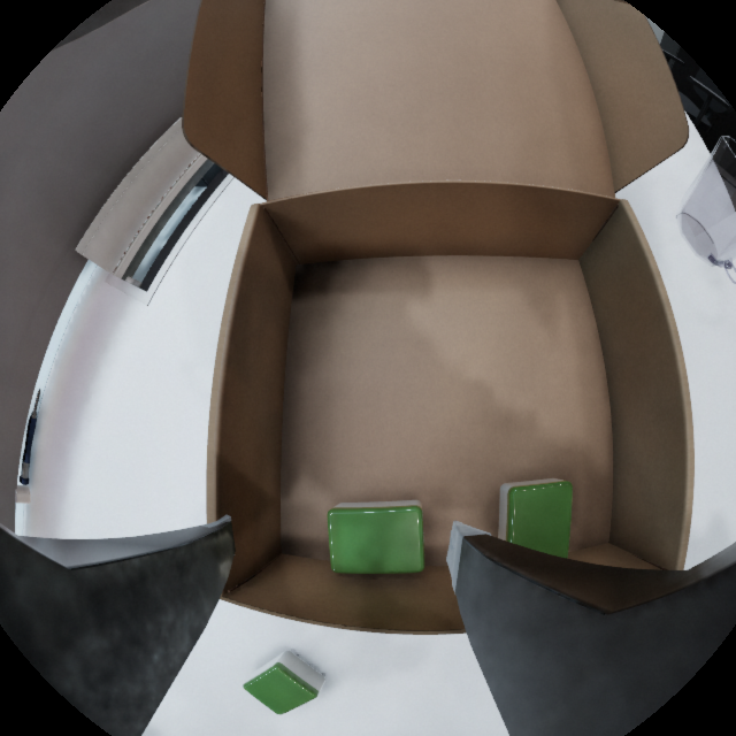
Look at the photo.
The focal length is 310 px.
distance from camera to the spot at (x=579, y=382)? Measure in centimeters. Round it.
around 15 cm
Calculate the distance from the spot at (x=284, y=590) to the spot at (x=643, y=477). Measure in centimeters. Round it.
around 18 cm
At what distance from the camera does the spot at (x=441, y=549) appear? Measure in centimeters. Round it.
around 14 cm
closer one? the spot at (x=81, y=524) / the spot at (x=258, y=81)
the spot at (x=258, y=81)
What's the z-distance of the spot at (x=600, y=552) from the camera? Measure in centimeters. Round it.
around 11 cm
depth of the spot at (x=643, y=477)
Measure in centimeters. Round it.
around 10 cm
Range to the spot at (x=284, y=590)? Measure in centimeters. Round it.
around 11 cm
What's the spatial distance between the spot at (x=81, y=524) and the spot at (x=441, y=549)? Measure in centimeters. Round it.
around 32 cm
